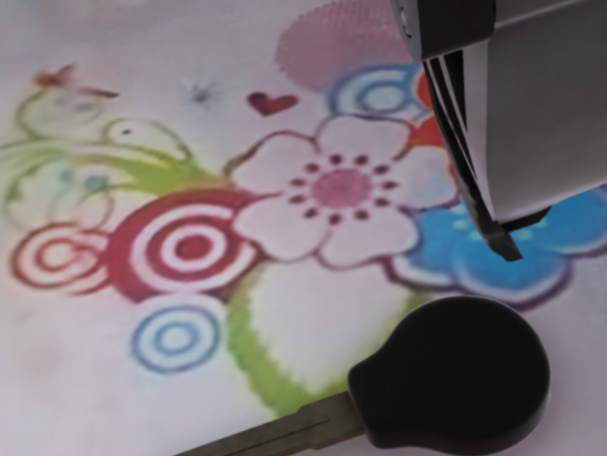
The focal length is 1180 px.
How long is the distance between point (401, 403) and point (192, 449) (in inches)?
1.35

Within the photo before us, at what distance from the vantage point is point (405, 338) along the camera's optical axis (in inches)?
7.61

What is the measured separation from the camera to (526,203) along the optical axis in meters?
0.136

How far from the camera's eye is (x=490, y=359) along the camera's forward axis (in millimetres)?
189

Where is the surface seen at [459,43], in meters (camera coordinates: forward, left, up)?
(0.098, -0.013, 0.015)

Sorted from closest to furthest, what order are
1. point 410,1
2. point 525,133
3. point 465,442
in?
point 410,1 → point 525,133 → point 465,442

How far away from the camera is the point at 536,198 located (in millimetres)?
136

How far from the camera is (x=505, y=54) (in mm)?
105

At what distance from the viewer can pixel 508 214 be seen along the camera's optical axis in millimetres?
141

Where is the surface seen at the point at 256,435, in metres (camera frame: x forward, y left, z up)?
(0.189, 0.007, -0.033)

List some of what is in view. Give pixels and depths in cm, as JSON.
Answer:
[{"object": "black car key", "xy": [452, 349], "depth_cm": 19.1}]

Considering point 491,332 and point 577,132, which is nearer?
point 577,132

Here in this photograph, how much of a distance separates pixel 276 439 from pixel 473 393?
3.2cm

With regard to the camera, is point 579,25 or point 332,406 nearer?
point 579,25

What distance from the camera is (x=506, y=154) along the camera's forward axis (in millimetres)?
120

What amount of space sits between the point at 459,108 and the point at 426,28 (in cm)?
2.8

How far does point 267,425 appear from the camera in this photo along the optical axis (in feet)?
0.623
